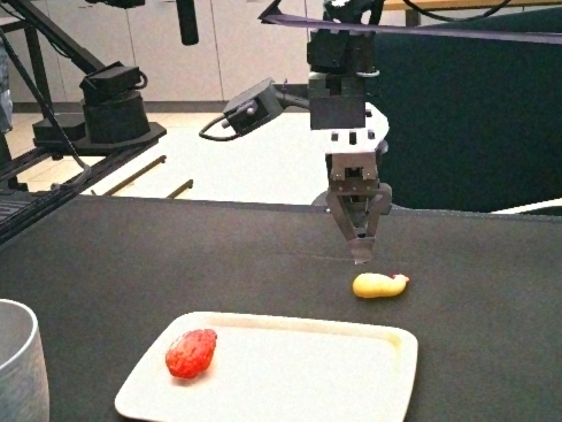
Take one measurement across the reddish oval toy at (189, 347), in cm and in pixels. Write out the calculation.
Actual size ≈ 3.4 cm
Endpoints: (180, 335), (205, 369)
Size in the image = sqrt((205 - 180)^2 + (369 - 335)^2) = 42 px
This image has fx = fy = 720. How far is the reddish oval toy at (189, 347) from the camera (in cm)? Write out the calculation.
Distance = focal length * actual size / size in the image = 720 * 3.4 / 42 = 58.3 cm
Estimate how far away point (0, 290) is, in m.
0.784
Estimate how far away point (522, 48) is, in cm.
129.5
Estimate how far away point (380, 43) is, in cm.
123.5
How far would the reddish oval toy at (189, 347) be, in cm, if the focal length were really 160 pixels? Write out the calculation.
Distance = focal length * actual size / size in the image = 160 * 3.4 / 42 = 13.0 cm
